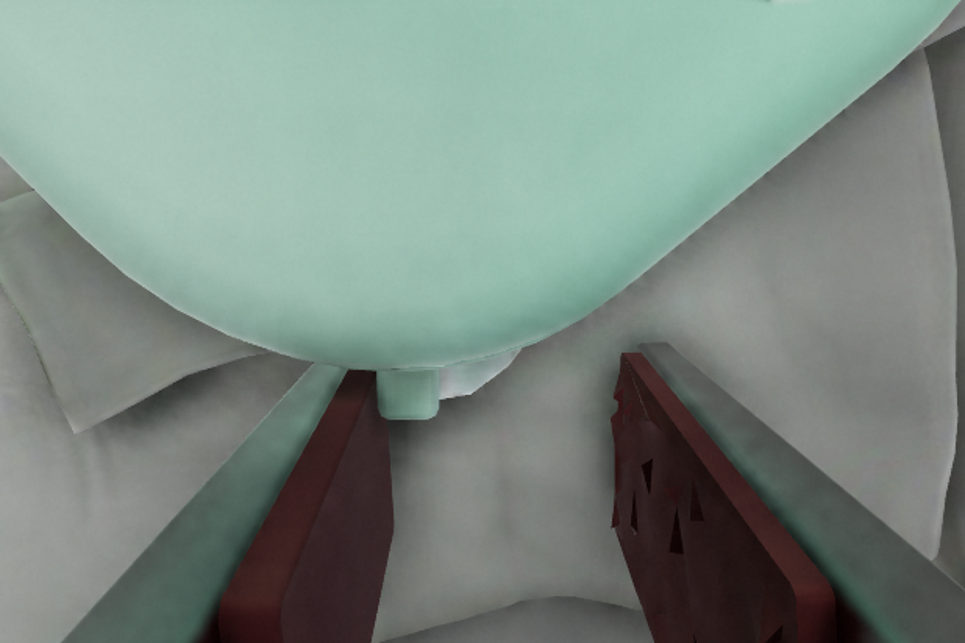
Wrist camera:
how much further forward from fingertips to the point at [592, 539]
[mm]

About 5 millimeters

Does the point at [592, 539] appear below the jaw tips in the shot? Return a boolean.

True

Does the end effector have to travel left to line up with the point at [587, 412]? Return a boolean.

False

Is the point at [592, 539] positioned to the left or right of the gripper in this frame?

Right

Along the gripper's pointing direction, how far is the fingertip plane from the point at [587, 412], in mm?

About 5 millimeters

